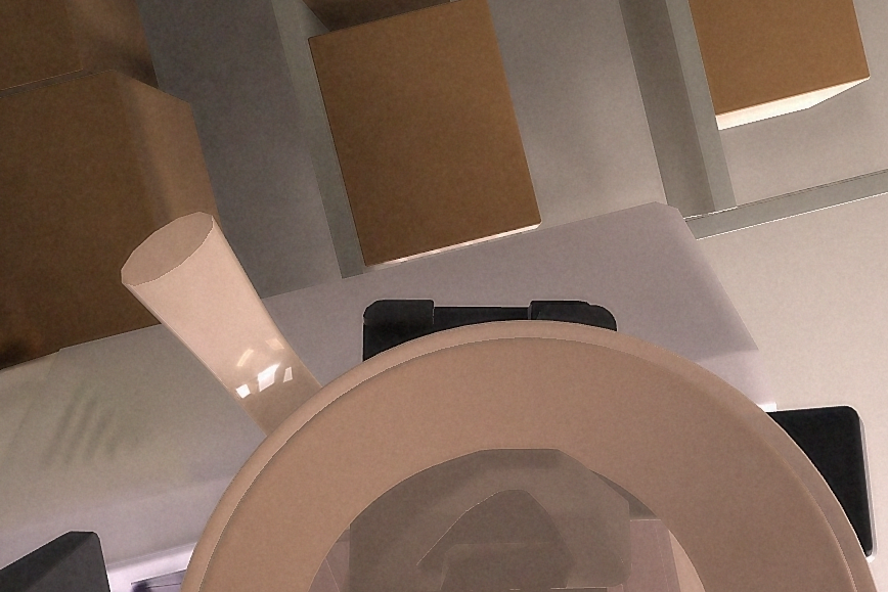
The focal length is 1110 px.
<question>What side-to-side motion aligns the claw with the spot at [848, 436]? In centimeters, please.</question>
<answer>right by 8.8 centimeters</answer>
<question>How far should the end effector advance along its axis to be level with the spot at [826, 455]? In centimeters, please.</question>
<answer>15.5 centimeters</answer>
<question>distance from camera to the spot at [532, 314]? In centimeters, please.</question>
<answer>30.4 centimeters</answer>
